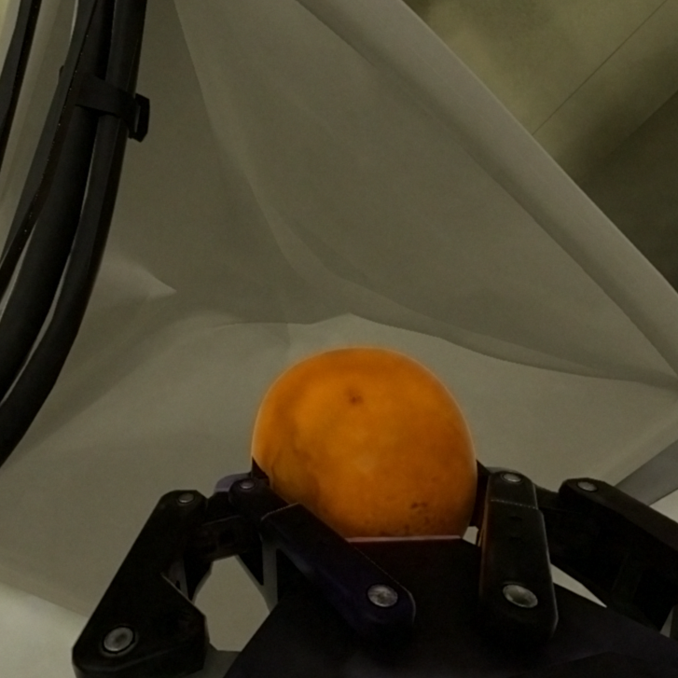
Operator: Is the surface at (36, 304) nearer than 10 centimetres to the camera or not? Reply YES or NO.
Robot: YES
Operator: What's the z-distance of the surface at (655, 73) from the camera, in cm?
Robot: ~95.3 centimetres
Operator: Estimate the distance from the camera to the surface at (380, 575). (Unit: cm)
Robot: ~6.9 centimetres
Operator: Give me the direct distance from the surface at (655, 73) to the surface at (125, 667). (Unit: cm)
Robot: ~116.1 centimetres
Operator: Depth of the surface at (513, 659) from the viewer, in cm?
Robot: ~6.1 centimetres
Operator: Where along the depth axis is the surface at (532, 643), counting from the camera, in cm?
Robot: ~6.3 centimetres
